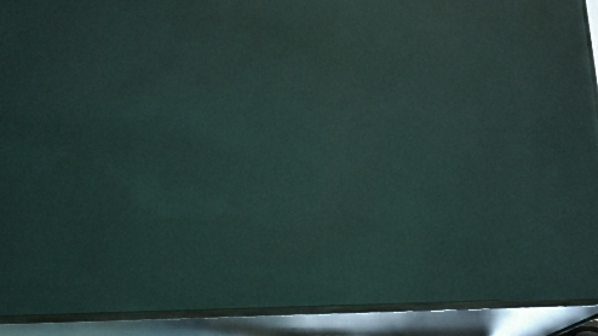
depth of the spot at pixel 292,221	0.10 metres.
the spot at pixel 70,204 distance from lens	0.10 metres.
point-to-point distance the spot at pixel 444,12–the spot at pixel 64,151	0.05 metres.
